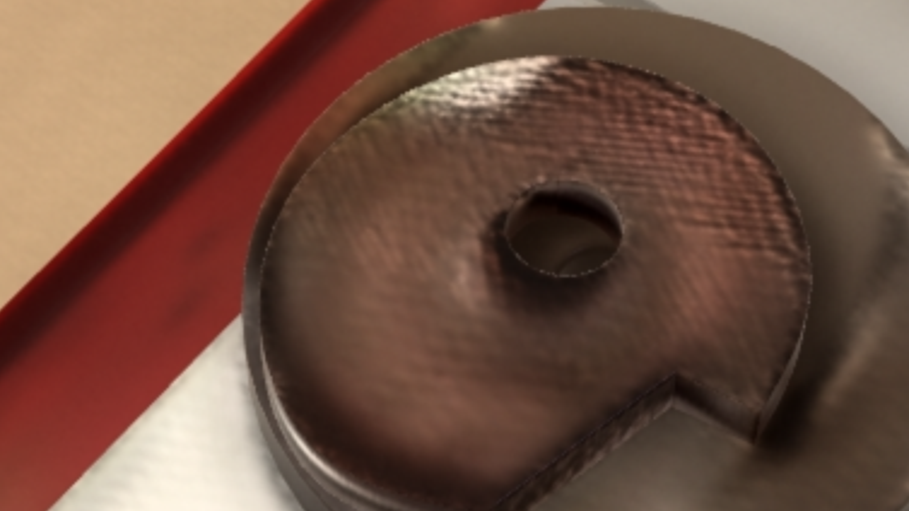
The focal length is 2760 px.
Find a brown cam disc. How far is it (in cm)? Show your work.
Pixel: (449, 345)
Edge pixels: (265, 385), (788, 189)
Size in the image = sqrt((788 - 265)^2 + (385 - 189)^2) = 559 px
Actual size ≈ 10.9 cm
Depth = focal length * actual size / size in the image = 2760 * 10.9 / 559 = 53.8 cm
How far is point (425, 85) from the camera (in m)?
0.551
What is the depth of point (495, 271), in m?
0.523
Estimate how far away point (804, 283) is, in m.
0.520
